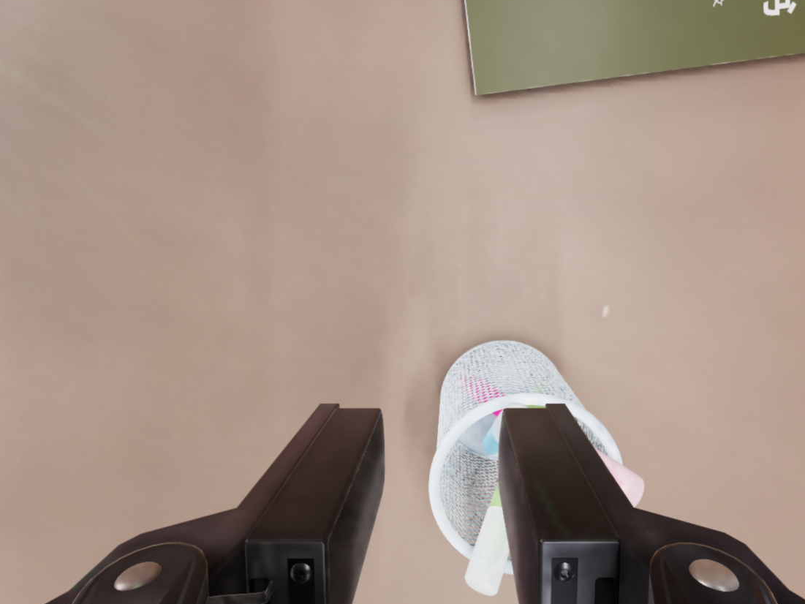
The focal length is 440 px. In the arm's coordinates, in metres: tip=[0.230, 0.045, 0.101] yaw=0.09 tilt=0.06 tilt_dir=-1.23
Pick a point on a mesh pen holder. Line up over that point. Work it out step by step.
Mesh pen holder: pixel (467, 423)
Going straight down, the gripper lands at: (446, 294)
Offset right in the image ~ 0.010 m
Offset up in the image ~ -0.040 m
Image right, in the arm's axes = (cos(yaw), sin(yaw)) = (cos(0.09), sin(0.09)) = (0.996, 0.090)
Image up, in the arm's axes = (-sin(yaw), cos(yaw)) = (-0.090, 0.996)
Move = offset right * image right + offset up * image up = 0.010 * (0.996, 0.090) + (-0.040) * (-0.090, 0.996) = (0.014, -0.039) m
New position = tip + move = (0.230, 0.045) + (0.014, -0.039) = (0.244, 0.006) m
Distance to move = sqrt(0.014**2 + (-0.039)**2) = 0.041 m
Lined up already (within 0.02 m)? 0.041 >= 0.02, so no
